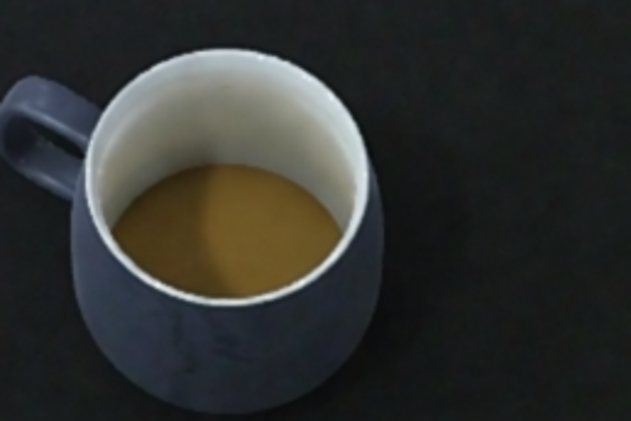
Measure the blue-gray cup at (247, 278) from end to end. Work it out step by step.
Physical span ≈ 10.5 cm
Endpoints: (144, 71), (305, 393)
Span in the image = √((305 - 144)² + (393 - 71)²) = 360 px
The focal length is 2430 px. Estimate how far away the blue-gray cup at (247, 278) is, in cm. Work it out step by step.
Distance from the camera = focal length × physical span / span in the image = 2430 × 10.5 / 360 = 70.9 cm
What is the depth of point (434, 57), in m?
0.780
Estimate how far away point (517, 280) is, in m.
0.743
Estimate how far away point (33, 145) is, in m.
0.749
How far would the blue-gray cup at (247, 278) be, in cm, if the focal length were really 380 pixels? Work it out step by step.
Distance from the camera = focal length × physical span / span in the image = 380 × 10.5 / 360 = 11.1 cm
